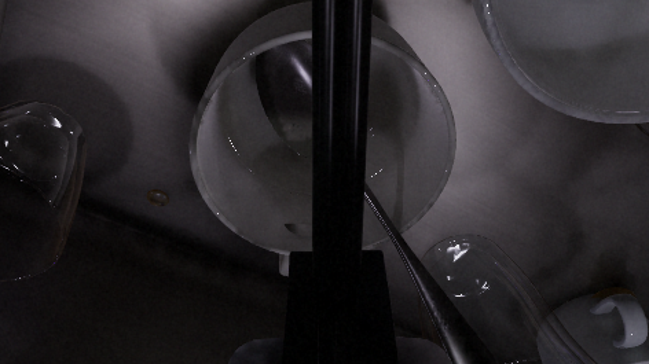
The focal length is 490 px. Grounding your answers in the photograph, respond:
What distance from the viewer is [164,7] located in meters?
0.240

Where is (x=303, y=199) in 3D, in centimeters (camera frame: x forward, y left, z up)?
(26.2, 1.2, -1.0)

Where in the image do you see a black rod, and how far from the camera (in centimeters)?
[329, 41], 8.0 centimeters

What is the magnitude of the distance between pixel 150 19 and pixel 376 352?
0.207 meters

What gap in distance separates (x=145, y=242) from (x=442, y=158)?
0.202m

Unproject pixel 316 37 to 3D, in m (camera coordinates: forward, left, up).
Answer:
(0.081, 0.001, 0.024)

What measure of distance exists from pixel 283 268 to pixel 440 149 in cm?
9.7

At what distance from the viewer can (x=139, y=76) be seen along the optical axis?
25.9 centimetres

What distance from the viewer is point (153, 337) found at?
10.92 inches

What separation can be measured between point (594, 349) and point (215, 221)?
260 millimetres

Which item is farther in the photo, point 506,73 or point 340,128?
point 506,73

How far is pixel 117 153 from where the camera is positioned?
283 mm

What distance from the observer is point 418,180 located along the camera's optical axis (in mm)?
231

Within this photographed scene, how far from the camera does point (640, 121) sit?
21.4 cm

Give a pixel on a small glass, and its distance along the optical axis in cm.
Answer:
[25, 191], 27.0 cm

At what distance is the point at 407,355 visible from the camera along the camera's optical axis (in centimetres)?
10.3

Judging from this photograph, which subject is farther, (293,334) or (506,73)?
(506,73)

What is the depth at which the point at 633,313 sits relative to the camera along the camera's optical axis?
0.975 feet

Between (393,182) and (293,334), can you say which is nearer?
(293,334)
